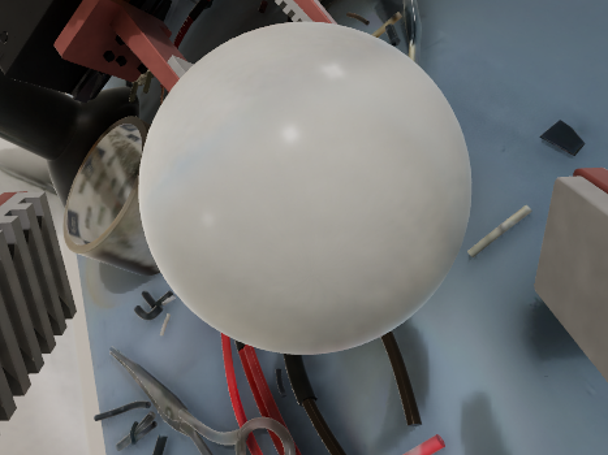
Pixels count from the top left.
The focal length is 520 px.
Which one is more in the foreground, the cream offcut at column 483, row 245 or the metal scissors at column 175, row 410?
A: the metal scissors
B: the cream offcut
B
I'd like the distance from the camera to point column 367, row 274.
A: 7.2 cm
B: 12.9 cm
A
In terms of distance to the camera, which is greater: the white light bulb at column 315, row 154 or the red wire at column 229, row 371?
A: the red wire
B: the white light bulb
A
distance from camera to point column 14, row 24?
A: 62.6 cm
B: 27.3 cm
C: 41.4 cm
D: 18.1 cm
D
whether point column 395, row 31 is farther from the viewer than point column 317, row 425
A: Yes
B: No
A
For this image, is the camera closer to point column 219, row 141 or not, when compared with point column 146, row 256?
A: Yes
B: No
A
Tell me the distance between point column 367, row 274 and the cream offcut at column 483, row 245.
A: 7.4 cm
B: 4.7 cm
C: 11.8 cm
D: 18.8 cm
C
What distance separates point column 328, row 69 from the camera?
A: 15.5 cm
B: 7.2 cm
B
